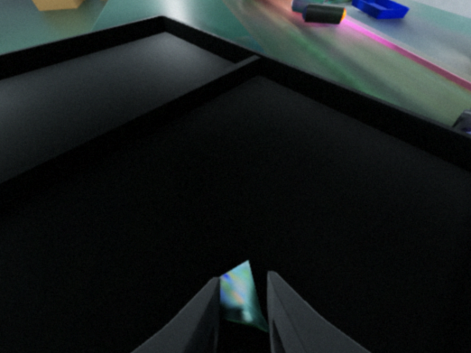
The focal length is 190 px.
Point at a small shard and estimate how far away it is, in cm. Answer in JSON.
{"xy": [238, 307], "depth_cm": 7.2}
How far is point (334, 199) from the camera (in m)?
0.135
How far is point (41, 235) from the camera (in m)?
0.119
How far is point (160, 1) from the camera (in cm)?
69.5
